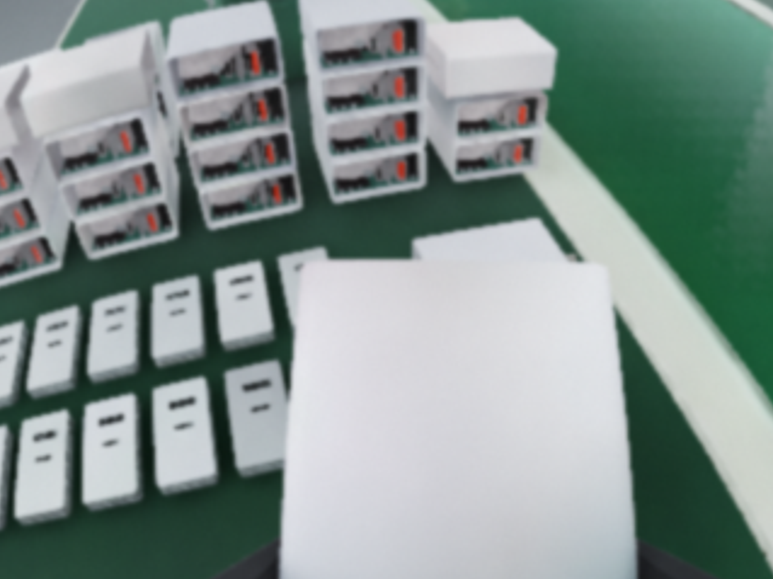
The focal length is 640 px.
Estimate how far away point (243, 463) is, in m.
0.23
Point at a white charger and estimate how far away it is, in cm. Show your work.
Position in the image: (403, 492)
Edge pixels: (284, 489), (632, 489)
Apparent size = 632 - 284 = 348 px
Actual size ≈ 5.2 cm
Depth = focal length * actual size / apparent size = 640 * 5.2 / 348 = 9.6 cm
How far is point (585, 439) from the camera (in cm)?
9.5
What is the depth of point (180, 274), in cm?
30.8
